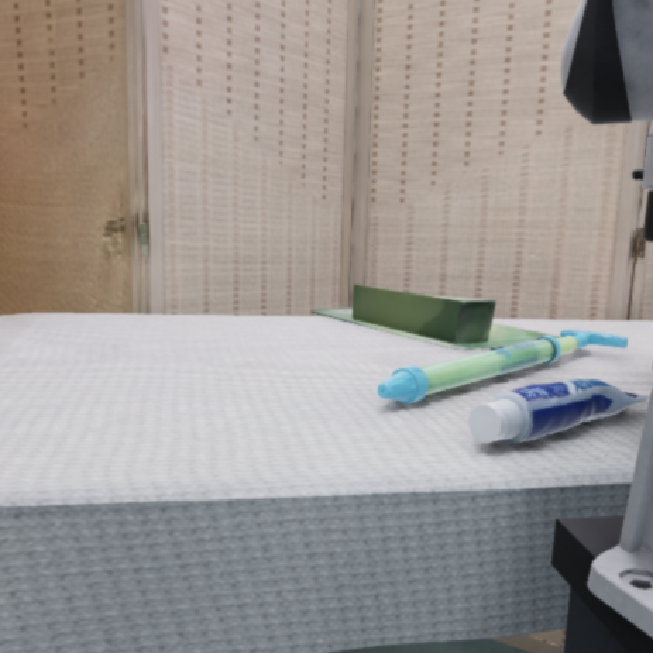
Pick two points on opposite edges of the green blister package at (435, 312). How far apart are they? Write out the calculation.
Actual span ≈ 5.8 cm
Edge pixels: (432, 343), (438, 296)
Apparent span = √((438 - 432)² + (343 - 296)²) = 47 px
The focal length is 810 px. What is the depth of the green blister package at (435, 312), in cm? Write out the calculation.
Distance = focal length × actual span / apparent span = 810 × 5.8 / 47 = 100.0 cm
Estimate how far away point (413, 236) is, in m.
1.558
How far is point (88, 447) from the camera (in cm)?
51.5
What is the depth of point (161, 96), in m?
1.154
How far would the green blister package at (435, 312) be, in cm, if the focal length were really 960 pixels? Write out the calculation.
Distance = focal length × actual span / apparent span = 960 × 5.8 / 47 = 118.5 cm
